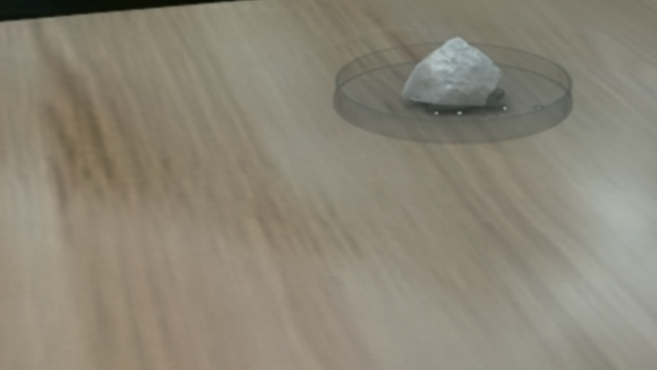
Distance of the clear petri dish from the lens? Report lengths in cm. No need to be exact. 55
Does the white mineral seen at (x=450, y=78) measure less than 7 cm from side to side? yes
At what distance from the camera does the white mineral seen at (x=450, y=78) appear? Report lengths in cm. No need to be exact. 53
